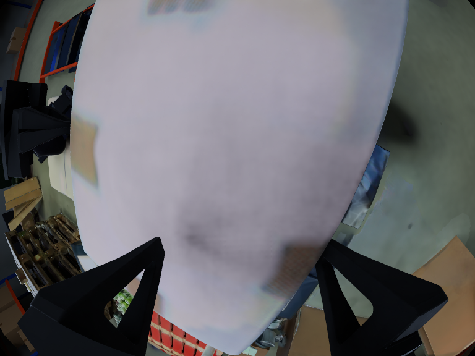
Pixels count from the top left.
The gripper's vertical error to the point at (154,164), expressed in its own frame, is 41 mm up.
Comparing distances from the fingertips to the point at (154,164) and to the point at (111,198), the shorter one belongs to the point at (154,164).
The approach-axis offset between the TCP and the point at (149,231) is 20 mm.
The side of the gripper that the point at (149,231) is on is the left.
